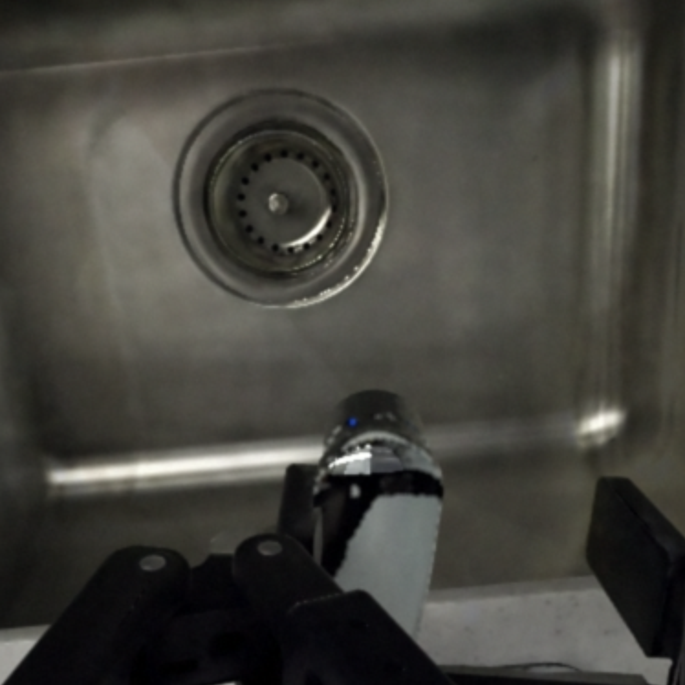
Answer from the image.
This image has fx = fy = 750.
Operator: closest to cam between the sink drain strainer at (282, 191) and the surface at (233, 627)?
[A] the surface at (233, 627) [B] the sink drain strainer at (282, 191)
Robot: A
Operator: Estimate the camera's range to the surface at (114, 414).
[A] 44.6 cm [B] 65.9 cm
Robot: A
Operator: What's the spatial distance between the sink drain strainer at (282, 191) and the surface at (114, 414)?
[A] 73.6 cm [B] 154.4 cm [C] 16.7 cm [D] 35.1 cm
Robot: C
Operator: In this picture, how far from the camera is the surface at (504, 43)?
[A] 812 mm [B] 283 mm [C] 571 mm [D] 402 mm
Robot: D
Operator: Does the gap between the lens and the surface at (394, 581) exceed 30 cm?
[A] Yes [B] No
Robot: B
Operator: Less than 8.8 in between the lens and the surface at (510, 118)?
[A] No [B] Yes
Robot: A
